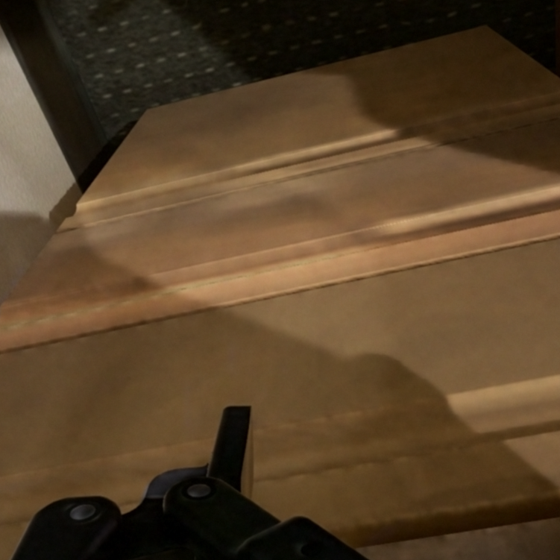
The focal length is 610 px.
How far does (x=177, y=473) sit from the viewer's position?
0.408 feet

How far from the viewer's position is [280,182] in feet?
1.388

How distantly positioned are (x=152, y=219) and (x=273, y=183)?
86 millimetres

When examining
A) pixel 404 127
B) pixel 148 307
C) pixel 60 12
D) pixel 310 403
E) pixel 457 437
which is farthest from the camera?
pixel 60 12

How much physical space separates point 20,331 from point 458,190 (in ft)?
0.832

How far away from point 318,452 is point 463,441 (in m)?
0.050

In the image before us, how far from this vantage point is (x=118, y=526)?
10.1 centimetres

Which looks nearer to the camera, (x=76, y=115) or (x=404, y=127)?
(x=404, y=127)

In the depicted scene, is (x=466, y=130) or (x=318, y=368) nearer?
(x=318, y=368)

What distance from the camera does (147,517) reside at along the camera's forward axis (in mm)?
110

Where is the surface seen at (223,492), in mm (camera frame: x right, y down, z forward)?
(-10, 37, 107)

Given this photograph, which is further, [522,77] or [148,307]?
[522,77]

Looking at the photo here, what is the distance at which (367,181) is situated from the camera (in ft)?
1.254

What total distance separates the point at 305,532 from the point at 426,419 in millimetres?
132

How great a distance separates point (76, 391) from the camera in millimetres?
276

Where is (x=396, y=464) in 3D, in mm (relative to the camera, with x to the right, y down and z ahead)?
(38, 59, 194)

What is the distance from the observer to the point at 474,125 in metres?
0.414

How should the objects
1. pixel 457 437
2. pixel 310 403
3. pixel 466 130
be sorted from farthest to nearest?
pixel 466 130
pixel 310 403
pixel 457 437

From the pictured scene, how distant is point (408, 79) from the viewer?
54.4 cm

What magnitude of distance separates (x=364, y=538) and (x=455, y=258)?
14.9cm

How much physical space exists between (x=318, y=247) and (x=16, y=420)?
0.169m

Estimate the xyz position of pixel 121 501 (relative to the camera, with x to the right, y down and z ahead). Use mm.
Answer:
(-56, 79, 219)

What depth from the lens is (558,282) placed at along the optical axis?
0.812 ft
